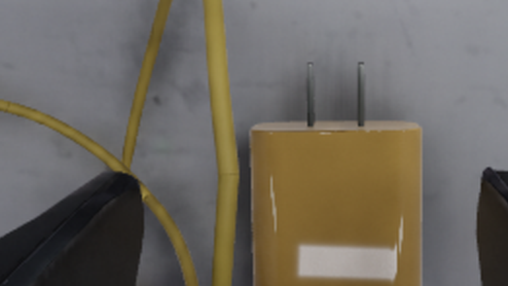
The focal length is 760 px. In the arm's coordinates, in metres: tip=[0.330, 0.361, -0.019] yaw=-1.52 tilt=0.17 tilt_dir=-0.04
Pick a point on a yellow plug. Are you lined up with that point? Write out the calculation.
Yellow plug: pixel (318, 187)
Going straight down, the gripper lands at: (316, 203)
Error right in the image ≈ 0.000 m
Error up in the image ≈ 0.004 m
Image right, in the arm's axes = (cos(yaw), sin(yaw)) = (cos(-1.52), sin(-1.52)) = (0.051, -0.999)
Image up, in the arm's axes = (-sin(yaw), cos(yaw)) = (0.999, 0.051)
Move = error right × image right + error up × image up = 0.000 × (0.051, -0.999) + 0.004 × (0.999, 0.051) = (0.004, 0.000) m
Target = tip + move = (0.330, 0.361) + (0.004, 0.000) = (0.334, 0.361) m
Length of the move = √(0.004² + 0.000²) = 0.004 m
Lined up (within 0.02 m)? 0.004 < 0.02, so yes
